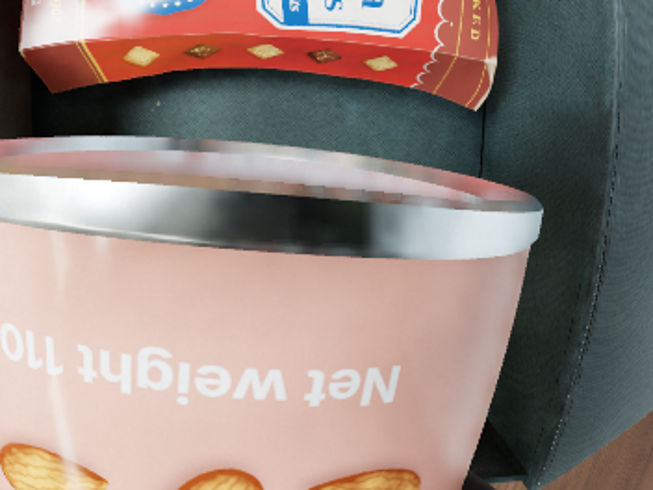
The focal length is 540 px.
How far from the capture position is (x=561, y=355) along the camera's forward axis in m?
0.157

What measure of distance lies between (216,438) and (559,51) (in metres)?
0.168

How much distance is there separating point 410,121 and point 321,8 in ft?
0.245

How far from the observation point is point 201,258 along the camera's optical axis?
0.097 ft

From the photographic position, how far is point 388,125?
0.669 feet

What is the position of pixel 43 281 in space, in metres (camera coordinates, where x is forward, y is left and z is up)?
(0.030, 0.017, -0.002)

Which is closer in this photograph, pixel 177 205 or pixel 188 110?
pixel 177 205

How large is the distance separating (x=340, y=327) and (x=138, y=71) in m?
0.149

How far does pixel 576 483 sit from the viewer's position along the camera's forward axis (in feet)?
0.887

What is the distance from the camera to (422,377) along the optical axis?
1.45 inches

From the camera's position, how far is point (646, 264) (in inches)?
6.67

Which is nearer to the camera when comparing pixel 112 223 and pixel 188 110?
pixel 112 223

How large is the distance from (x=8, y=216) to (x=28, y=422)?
1.5 cm

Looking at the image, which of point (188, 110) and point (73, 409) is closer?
point (73, 409)

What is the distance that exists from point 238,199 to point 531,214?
0.025 m

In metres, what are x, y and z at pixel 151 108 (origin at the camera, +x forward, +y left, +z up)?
(0.187, 0.062, 0.051)

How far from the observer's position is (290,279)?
31mm

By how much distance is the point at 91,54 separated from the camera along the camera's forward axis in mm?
141

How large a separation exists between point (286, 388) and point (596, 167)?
14.2 cm

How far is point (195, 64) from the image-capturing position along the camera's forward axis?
0.525 ft

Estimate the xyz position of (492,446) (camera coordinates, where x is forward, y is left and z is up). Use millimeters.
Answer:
(179, -62, -68)
